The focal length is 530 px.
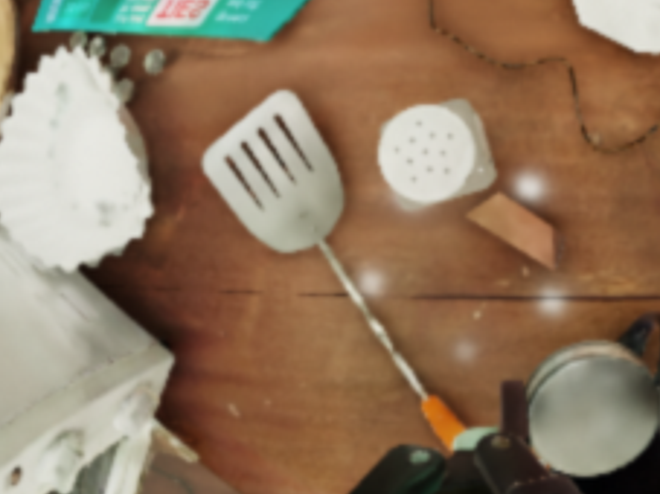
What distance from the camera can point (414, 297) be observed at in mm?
323

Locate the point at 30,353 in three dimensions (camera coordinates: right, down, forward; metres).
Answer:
(-0.179, 0.058, 0.275)

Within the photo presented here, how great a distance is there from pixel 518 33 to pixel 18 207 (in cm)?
38.1

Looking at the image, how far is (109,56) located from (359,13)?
202mm

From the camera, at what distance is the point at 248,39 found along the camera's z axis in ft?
1.067

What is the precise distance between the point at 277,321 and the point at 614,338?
0.220m

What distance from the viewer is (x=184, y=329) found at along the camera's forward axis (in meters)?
0.384

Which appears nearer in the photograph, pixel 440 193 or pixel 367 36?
pixel 440 193

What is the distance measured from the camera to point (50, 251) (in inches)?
14.43

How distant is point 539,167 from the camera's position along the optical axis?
28.7 cm

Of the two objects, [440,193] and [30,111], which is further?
[30,111]

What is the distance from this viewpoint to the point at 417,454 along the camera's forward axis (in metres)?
0.108

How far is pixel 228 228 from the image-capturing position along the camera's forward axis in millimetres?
358

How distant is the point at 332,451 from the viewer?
36.1cm

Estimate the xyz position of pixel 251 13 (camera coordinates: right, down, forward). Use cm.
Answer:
(-5.8, -14.7, 31.9)

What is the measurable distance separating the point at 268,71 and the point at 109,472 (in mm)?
344

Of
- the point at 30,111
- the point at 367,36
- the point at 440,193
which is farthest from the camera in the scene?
the point at 30,111
